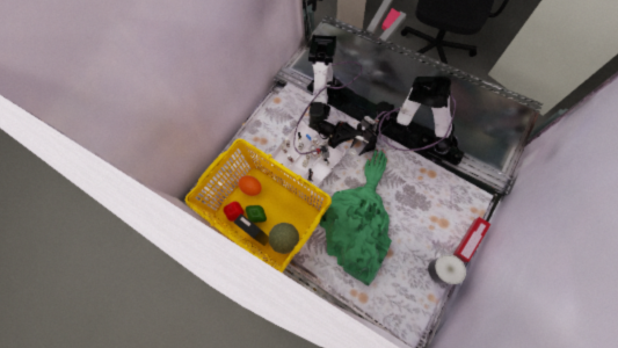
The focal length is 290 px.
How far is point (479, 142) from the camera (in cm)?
135.2
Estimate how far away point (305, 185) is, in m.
1.09
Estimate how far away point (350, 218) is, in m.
1.15
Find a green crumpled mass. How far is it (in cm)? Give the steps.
Position in the image: (350, 216)
Opposite edges: (346, 189), (370, 284)
Apparent size = √((370 - 346)² + (284 - 189)²) = 98 px
True size ≈ 38.4 cm
Distance from the camera = focal length × true size / apparent size = 290 × 38.4 / 98 = 113.6 cm
